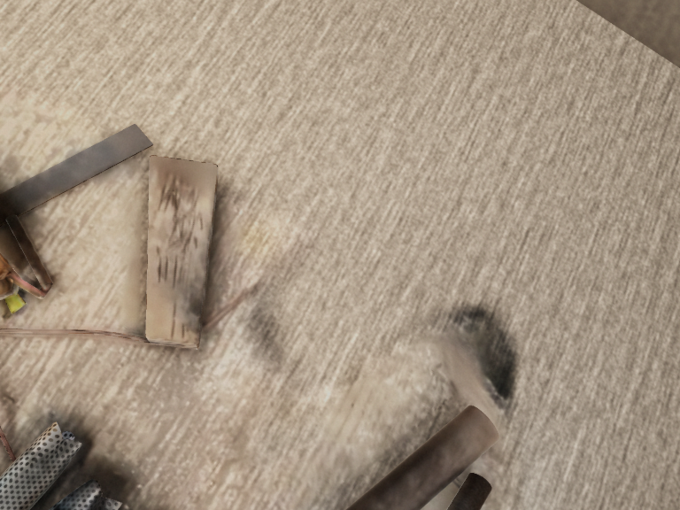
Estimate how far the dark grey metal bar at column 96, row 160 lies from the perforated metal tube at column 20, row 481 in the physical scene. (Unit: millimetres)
329mm
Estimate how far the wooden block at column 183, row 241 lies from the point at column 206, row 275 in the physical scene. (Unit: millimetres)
42mm
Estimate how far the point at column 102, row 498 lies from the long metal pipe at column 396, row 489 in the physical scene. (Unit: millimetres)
265mm
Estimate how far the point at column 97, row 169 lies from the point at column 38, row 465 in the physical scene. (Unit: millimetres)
305mm
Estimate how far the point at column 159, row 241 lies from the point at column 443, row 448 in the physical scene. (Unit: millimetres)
347mm
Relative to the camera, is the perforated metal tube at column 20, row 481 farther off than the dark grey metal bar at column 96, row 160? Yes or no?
No
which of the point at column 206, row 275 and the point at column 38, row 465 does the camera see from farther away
The point at column 206, row 275
